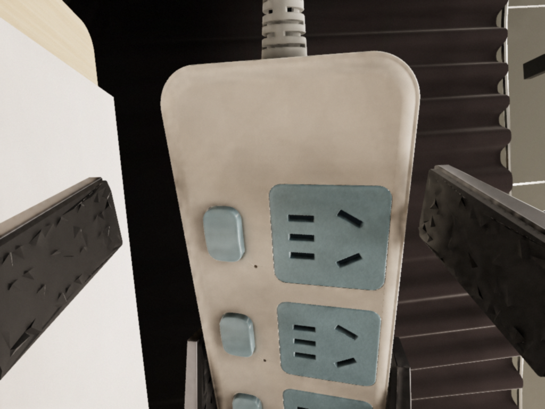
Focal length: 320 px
The axial distance from the jaws to the point at <32, 39> is 26.1 centimeters.
Relative to my fingers, the point at <74, 35> is on my left.
Relative to the jaws, the side-to-side position of the point at <66, 318> is 19.5 centimeters to the left.
Pointing the fingers straight at the point at <32, 39> calls for a shift of 24.2 centimeters to the left and 6.9 centimeters up.
Measured along the approach axis, the fingertips are short of the point at <66, 318> by 14.0 centimeters.
